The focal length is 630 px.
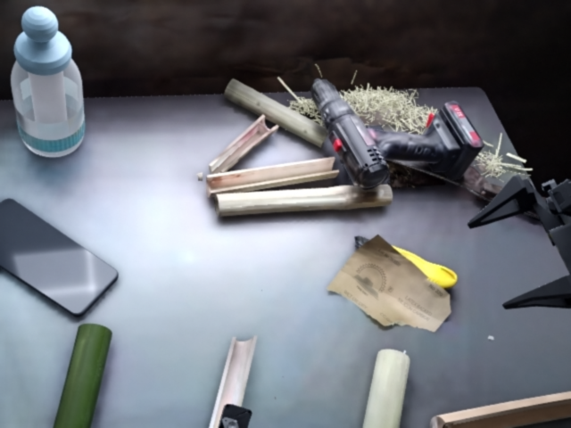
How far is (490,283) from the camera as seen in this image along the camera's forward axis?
917 mm

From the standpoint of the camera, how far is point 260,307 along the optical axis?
0.817 metres

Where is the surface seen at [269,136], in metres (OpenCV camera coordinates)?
(-0.024, -0.119, 0.972)

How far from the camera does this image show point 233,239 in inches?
33.93

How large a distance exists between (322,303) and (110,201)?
1.036ft

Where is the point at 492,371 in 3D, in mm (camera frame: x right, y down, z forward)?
(275, 210, 843)

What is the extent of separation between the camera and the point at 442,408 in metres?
0.799

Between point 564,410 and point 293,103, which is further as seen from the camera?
point 293,103

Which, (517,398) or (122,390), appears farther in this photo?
(517,398)

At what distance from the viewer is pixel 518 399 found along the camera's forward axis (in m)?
0.829

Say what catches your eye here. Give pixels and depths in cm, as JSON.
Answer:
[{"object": "black cordless drill", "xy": [365, 145], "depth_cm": 89.2}, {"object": "bamboo tube", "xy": [271, 109], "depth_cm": 96.5}, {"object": "split bamboo trough", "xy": [240, 185], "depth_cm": 90.5}, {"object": "tan sandpaper sheet", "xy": [415, 306], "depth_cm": 86.6}, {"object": "dark phone", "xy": [75, 283], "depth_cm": 77.0}]

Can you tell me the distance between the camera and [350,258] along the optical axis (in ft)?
2.860

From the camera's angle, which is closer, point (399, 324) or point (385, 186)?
point (399, 324)

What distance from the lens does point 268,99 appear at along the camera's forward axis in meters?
0.971

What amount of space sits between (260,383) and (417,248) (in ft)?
1.031

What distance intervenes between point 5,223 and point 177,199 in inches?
8.68

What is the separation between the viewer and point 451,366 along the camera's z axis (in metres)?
0.833

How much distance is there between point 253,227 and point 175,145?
0.173m
